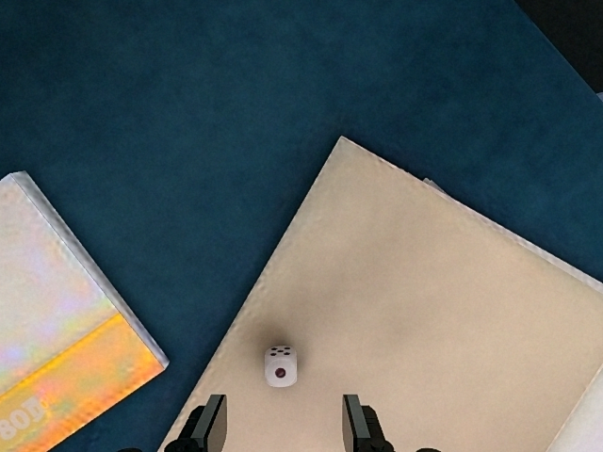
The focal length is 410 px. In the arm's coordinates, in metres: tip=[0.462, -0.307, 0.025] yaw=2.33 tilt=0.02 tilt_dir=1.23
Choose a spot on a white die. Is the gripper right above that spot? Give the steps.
White die: pixel (286, 362)
Spot straight below the gripper: (286, 378)
Error right in the image ≈ 0.000 m
Error up in the image ≈ 0.009 m
Image right, in the arm's axes = (cos(yaw), sin(yaw)) = (cos(2.33), sin(2.33)) = (-0.688, 0.725)
Image up, in the arm's axes = (-sin(yaw), cos(yaw)) = (-0.725, -0.688)
Move = error right · image right + error up · image up = 0.000 · (-0.688, 0.725) + 0.009 · (-0.725, -0.688) = (-0.007, -0.006) m
Target = tip + move = (0.462, -0.307) + (-0.007, -0.006) = (0.455, -0.313) m
Length of the move = √((-0.007)² + (-0.006)²) = 0.009 m
Lined up (within 0.02 m)? 0.009 < 0.02, so yes
